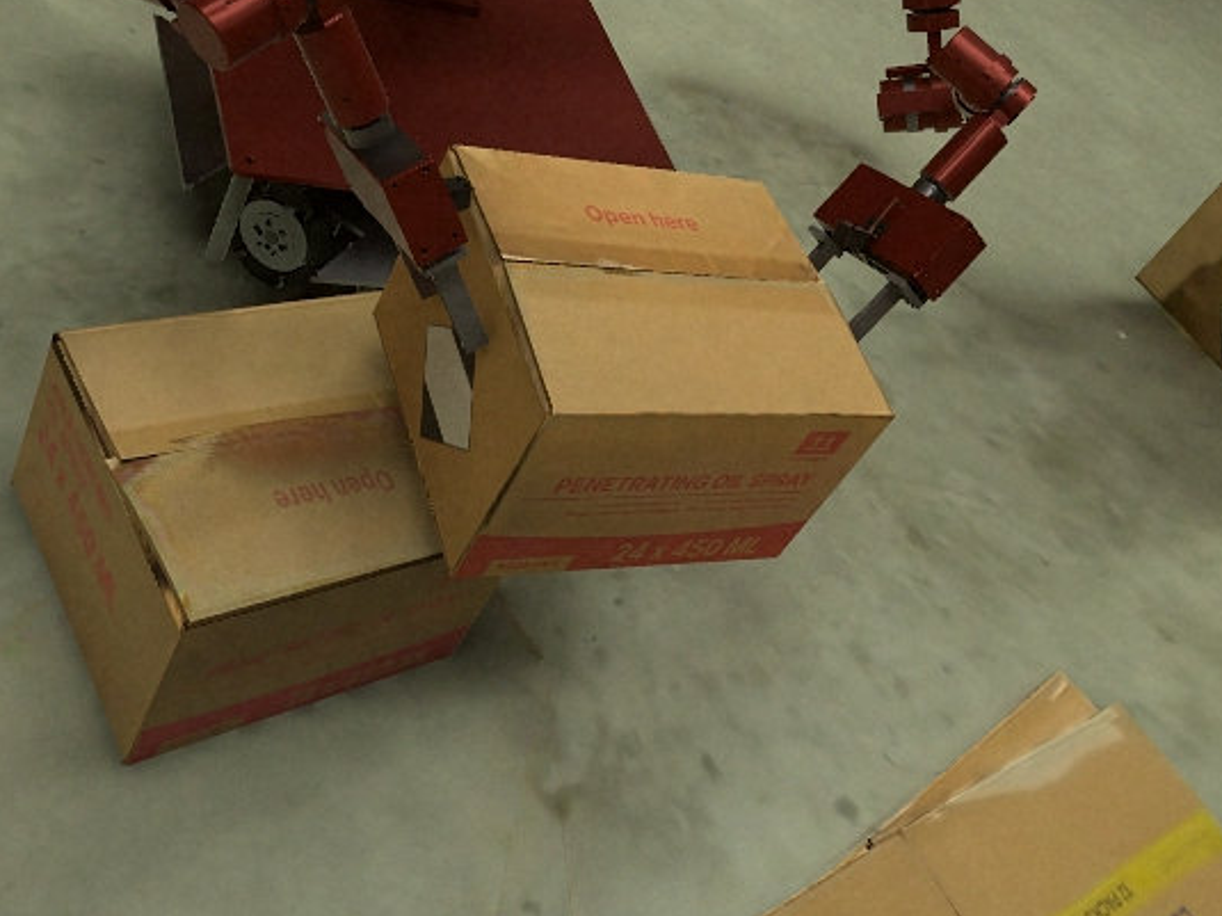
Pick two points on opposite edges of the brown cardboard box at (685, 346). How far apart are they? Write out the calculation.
Real size: about 41.6 cm
Opposite edges: (388, 365), (853, 336)
Size in pixels = sqrt((853 - 388)^2 + (365 - 336)^2) = 466 px
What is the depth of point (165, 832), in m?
1.135
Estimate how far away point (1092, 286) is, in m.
2.578
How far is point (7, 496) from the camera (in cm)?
129.0
